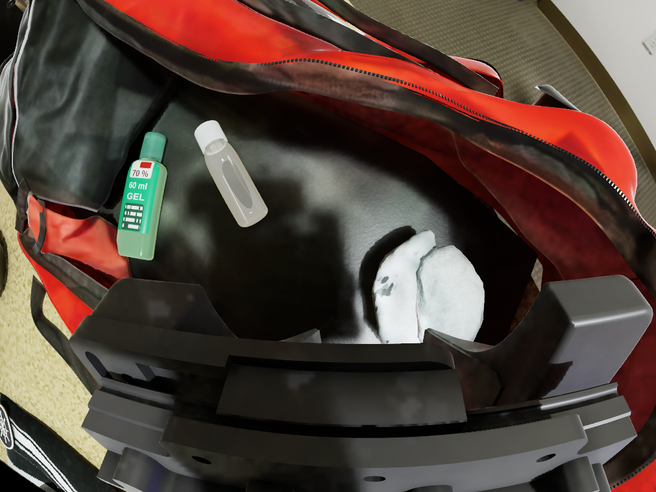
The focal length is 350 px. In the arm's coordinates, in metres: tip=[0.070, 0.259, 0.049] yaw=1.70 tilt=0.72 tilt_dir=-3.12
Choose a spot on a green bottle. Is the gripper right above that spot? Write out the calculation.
Green bottle: at (141, 193)
Spot straight below the gripper: (357, 311)
Gap right in the picture: about -0.191 m
Gap up in the picture: about 0.092 m
Picture right, in the arm's axes = (cos(yaw), sin(yaw)) = (cos(1.70), sin(1.70)) = (-0.129, 0.992)
Picture up, in the arm's axes = (-sin(yaw), cos(yaw)) = (-0.992, -0.129)
Move = gap right * picture right + gap up * picture up = -0.191 * (-0.129, 0.992) + 0.092 * (-0.992, -0.129) = (-0.067, -0.201) m
Goal = tip + move = (0.070, 0.259) + (-0.067, -0.201) = (0.003, 0.058) m
Length of the move = sqrt((-0.067)^2 + (-0.201)^2) = 0.212 m
Lined up (within 0.02 m)? 0.212 >= 0.02, so no
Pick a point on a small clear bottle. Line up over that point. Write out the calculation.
Small clear bottle: at (228, 184)
Spot straight below the gripper: (357, 311)
Gap right in the picture: about -0.103 m
Gap up in the picture: about 0.097 m
Picture right, in the arm's axes = (cos(yaw), sin(yaw)) = (cos(1.70), sin(1.70)) = (-0.129, 0.992)
Picture up, in the arm's axes = (-sin(yaw), cos(yaw)) = (-0.992, -0.129)
Move = gap right * picture right + gap up * picture up = -0.103 * (-0.129, 0.992) + 0.097 * (-0.992, -0.129) = (-0.083, -0.115) m
Goal = tip + move = (0.070, 0.259) + (-0.083, -0.115) = (-0.013, 0.144) m
Length of the move = sqrt((-0.083)^2 + (-0.115)^2) = 0.142 m
Lined up already (within 0.02 m)? 0.142 >= 0.02, so no
